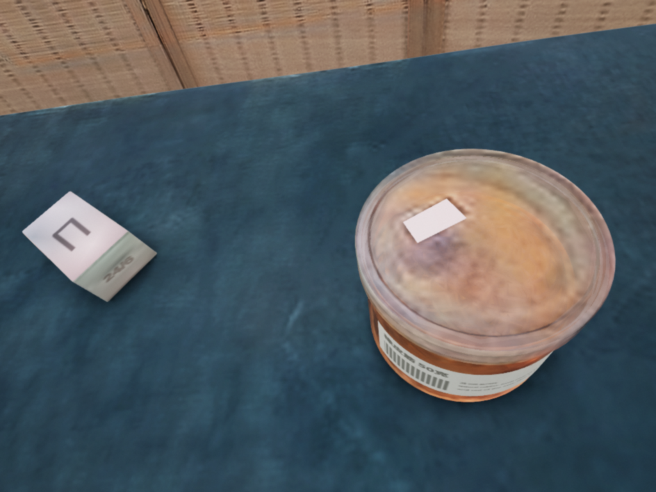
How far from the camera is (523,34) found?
73.8 centimetres

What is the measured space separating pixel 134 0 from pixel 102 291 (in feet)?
2.30

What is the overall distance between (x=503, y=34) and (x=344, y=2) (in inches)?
11.46

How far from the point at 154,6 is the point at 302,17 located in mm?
260

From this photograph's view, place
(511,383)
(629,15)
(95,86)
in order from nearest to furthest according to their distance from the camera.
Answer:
1. (511,383)
2. (629,15)
3. (95,86)

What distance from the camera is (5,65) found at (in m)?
0.81

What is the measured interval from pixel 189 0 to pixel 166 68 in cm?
14.5

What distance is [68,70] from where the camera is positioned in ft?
2.70

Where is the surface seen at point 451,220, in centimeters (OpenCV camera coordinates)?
(4.4, -0.9, 14.7)

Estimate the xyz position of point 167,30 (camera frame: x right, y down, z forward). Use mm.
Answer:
(-294, -395, 759)

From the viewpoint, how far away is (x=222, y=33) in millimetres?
773

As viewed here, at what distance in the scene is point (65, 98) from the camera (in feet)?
2.87

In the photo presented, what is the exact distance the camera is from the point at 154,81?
2.792 feet

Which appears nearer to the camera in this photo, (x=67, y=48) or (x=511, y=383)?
(x=511, y=383)

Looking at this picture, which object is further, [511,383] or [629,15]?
[629,15]

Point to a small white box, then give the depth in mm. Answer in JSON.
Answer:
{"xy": [106, 268], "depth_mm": 218}

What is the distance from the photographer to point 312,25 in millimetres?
764

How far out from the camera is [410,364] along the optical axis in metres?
0.16
